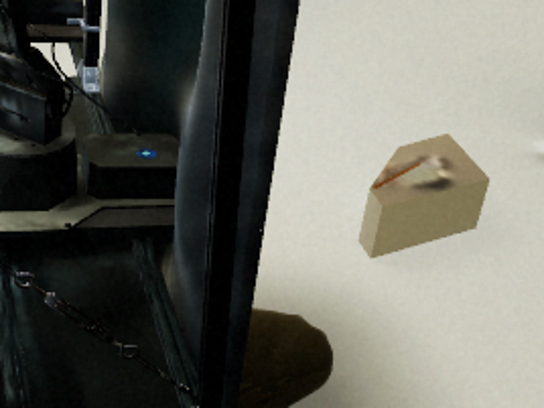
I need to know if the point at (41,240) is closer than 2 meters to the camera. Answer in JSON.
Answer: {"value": true}
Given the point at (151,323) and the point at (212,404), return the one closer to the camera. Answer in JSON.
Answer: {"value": "point at (212,404)"}
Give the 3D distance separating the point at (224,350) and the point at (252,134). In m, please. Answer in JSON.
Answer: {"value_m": 0.20}
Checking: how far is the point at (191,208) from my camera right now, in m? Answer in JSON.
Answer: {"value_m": 1.05}
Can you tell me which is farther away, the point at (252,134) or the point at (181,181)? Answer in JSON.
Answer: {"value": "point at (181,181)"}
